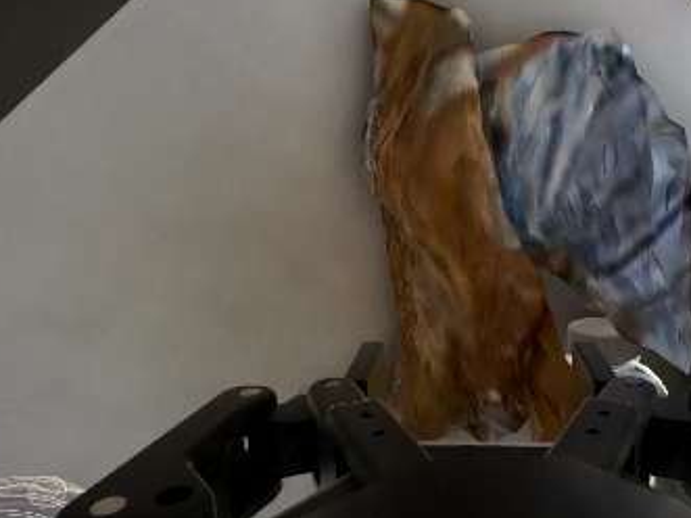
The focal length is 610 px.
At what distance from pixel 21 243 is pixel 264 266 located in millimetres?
77

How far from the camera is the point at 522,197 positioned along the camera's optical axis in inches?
7.46

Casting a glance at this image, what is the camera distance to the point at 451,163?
0.617 feet

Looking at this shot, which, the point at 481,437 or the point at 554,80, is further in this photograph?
the point at 481,437

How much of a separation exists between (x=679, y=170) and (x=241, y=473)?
0.16 meters

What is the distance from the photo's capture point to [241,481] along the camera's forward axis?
15.5cm

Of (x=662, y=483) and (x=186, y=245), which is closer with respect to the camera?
(x=186, y=245)

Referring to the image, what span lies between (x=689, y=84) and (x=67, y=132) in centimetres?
22.6

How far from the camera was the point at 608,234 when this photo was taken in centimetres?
18.4

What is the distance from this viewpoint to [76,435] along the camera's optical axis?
244mm

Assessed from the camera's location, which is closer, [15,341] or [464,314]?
[464,314]

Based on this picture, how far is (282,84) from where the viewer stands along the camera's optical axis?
22.2cm

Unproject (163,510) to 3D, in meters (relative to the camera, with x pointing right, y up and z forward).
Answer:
(-0.028, -0.041, 0.104)

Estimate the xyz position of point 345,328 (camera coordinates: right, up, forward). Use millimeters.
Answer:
(1, -27, 240)

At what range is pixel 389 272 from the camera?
0.775 ft

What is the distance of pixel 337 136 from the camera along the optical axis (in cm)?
22.6

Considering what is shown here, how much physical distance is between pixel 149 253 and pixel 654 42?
0.666 feet

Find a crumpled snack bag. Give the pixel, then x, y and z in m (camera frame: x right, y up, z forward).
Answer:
(550, 126), at (0.065, 0.042, 0.185)
